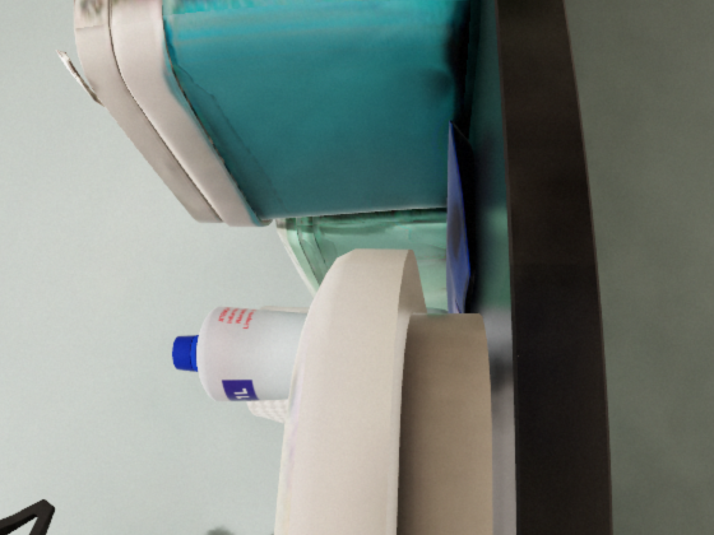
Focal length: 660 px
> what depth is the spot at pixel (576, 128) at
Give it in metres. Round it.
That's 0.19 m.
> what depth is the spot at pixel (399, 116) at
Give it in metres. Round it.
That's 0.32 m.
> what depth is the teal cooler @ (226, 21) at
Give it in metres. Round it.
That's 0.26 m.
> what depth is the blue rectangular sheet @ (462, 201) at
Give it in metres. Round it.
That's 0.30 m.
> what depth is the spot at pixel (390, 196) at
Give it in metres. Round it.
That's 0.41 m.
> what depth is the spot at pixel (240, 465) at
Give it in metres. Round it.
That's 0.70 m.
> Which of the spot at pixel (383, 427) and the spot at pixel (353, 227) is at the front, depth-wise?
The spot at pixel (383, 427) is nearer the lens.
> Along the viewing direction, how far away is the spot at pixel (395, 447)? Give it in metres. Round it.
0.11 m from the camera.
